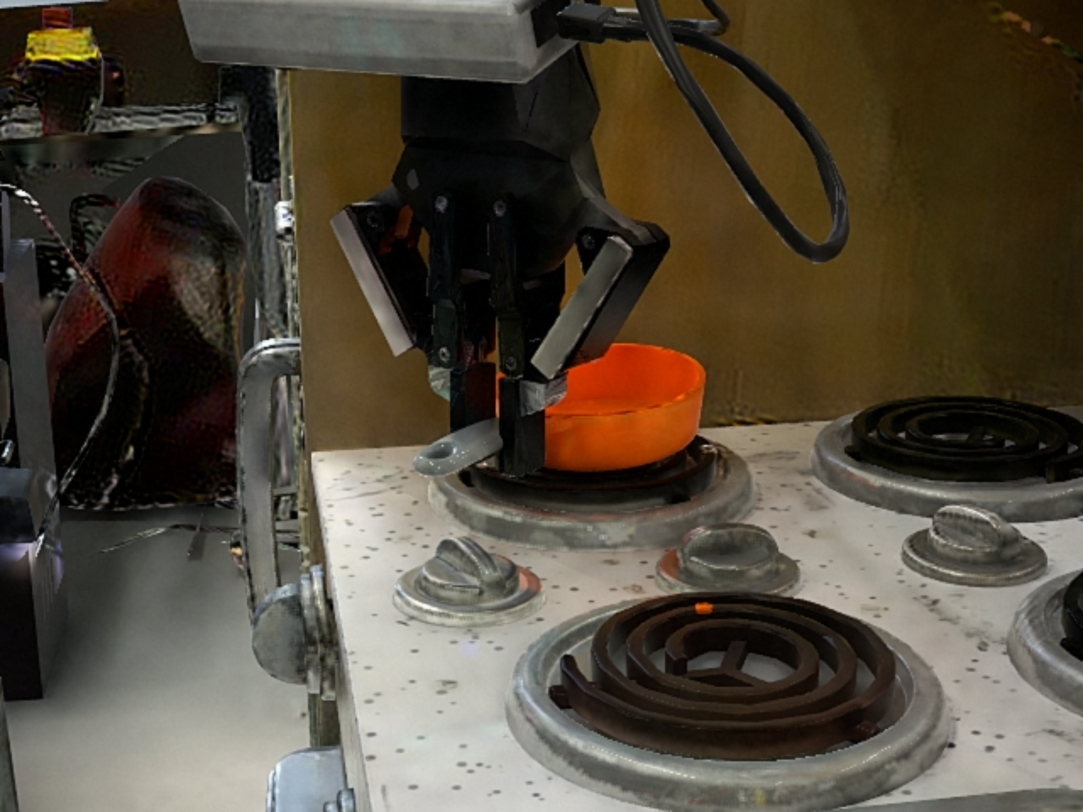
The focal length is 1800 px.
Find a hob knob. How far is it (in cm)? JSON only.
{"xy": [752, 555], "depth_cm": 64.9}
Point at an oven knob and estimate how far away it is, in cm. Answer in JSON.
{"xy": [288, 630], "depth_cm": 73.6}
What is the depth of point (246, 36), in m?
0.58
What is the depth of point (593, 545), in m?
0.68
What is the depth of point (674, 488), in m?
0.71
